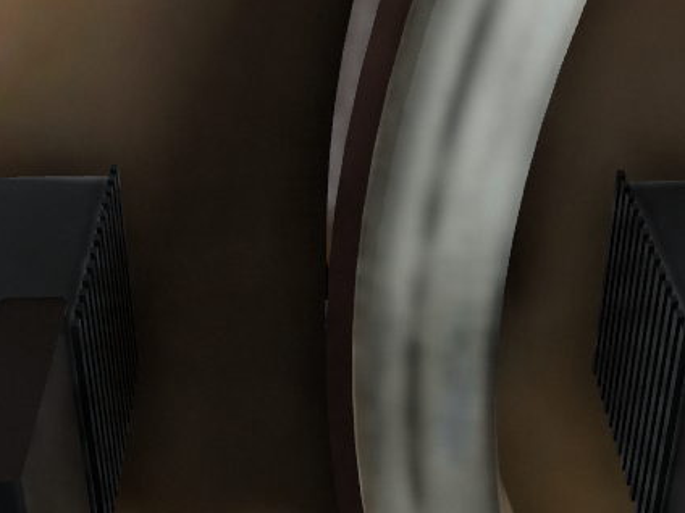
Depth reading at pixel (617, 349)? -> 8.6 cm
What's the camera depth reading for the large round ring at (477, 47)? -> 6.7 cm
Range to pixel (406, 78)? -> 6.8 cm
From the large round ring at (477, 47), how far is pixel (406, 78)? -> 0.4 cm
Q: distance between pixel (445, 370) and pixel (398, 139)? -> 1.5 cm
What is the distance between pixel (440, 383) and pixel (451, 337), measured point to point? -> 0.3 cm
